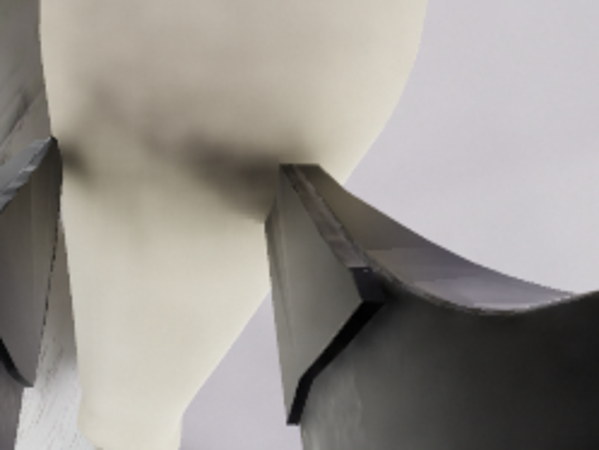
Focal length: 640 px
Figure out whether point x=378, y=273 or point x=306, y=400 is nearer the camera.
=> point x=378, y=273
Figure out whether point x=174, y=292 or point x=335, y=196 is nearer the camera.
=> point x=335, y=196
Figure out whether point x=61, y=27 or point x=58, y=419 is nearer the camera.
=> point x=61, y=27
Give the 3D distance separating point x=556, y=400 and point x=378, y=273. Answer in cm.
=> 3.4
